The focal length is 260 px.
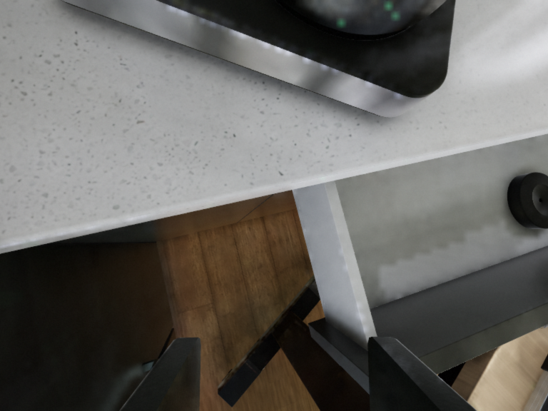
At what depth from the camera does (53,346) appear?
0.884 ft

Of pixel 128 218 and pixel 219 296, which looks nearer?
pixel 128 218

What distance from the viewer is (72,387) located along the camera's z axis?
284mm

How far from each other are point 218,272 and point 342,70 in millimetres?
977

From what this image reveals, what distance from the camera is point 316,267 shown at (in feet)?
1.10

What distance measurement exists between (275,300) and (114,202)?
1.00 metres

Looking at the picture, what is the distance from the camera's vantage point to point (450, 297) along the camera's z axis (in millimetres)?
329

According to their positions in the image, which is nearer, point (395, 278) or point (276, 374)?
point (395, 278)

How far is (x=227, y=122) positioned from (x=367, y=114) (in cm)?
10.7

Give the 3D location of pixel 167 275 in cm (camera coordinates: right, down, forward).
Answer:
(-41.5, 26.9, 98.5)

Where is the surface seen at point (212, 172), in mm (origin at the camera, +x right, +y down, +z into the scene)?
(-41, -22, 167)

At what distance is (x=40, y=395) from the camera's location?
23.7 cm

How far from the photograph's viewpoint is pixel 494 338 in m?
0.24

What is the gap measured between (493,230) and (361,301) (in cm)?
30.9

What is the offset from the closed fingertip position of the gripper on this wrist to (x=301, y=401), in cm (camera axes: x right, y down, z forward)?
(10.4, 74.1, 97.1)

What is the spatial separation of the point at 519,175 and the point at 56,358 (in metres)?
0.69

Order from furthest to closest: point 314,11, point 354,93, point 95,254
point 95,254 > point 354,93 > point 314,11

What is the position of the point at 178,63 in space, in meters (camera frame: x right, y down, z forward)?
(-0.064, -0.095, 0.171)

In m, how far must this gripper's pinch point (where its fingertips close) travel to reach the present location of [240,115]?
0.15

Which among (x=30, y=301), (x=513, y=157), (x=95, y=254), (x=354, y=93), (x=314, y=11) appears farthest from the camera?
(x=513, y=157)

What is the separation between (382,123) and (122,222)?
19.9 cm

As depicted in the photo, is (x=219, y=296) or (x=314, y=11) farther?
(x=219, y=296)

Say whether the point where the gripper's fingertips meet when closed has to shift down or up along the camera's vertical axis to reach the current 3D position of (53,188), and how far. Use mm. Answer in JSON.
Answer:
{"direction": "up", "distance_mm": 53}

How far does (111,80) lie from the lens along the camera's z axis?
6.30 inches

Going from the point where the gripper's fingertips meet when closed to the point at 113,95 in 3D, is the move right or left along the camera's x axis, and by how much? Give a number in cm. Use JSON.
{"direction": "left", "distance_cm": 10.4}

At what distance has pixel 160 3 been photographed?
0.14m

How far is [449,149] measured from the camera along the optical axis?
0.703ft
